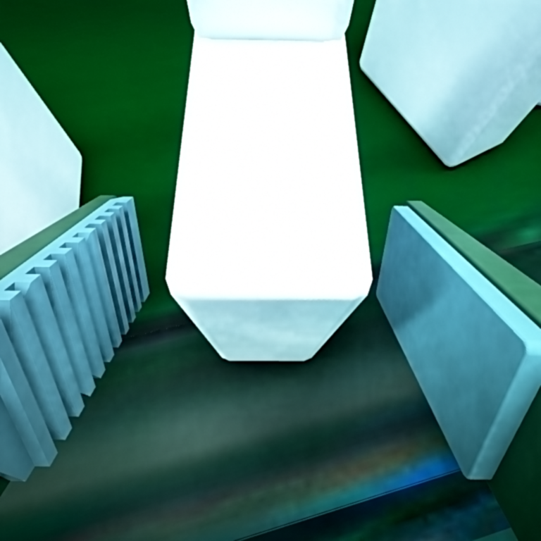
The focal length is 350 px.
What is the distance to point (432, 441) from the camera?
9.0 cm

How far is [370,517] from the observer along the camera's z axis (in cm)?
8.6

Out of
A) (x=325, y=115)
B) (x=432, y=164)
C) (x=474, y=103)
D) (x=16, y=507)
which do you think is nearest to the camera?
(x=325, y=115)

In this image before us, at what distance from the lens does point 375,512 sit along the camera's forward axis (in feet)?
0.28

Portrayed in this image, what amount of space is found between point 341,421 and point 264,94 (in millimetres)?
78

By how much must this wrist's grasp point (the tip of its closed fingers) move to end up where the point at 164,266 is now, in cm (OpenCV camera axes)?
(-3.1, 0.3, 3.0)

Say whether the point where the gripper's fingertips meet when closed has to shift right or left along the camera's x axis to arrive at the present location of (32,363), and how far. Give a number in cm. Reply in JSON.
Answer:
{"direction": "left", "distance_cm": 2.7}

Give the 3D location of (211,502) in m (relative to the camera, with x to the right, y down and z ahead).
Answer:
(-0.014, 0.056, 0.084)

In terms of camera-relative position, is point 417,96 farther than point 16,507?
Yes

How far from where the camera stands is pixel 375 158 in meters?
0.13

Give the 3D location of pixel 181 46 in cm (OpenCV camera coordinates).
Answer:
(-3.7, -9.4, 14.8)

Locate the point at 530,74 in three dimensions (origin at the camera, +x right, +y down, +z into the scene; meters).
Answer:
(0.066, -0.050, 0.090)

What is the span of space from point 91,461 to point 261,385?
45 millimetres

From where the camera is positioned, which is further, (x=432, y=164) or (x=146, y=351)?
(x=432, y=164)

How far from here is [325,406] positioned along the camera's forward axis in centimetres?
9.2

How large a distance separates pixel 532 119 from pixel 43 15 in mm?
207

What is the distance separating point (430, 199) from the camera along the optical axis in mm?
122

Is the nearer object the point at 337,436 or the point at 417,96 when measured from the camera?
the point at 337,436

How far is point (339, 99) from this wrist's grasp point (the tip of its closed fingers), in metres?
0.04

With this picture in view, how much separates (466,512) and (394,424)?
2.6cm

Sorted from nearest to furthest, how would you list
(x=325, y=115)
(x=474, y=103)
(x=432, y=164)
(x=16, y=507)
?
(x=325, y=115) → (x=16, y=507) → (x=474, y=103) → (x=432, y=164)

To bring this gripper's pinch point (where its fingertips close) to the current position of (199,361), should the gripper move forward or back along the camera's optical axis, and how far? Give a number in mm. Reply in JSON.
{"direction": "forward", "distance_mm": 17}

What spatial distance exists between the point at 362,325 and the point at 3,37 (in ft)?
0.61

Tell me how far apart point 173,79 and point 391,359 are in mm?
131

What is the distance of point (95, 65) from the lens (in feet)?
0.47

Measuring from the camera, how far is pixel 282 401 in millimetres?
92

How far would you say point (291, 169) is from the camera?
0.05 meters
